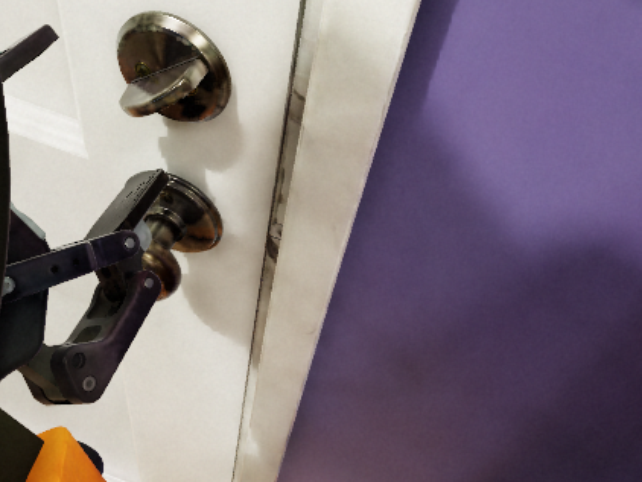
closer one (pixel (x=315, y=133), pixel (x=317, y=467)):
Pixel (x=315, y=133)
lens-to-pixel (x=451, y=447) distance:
19.7 inches
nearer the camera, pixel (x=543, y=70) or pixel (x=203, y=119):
Pixel (x=543, y=70)
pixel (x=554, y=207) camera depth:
11.4 inches
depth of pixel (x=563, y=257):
12.2 inches
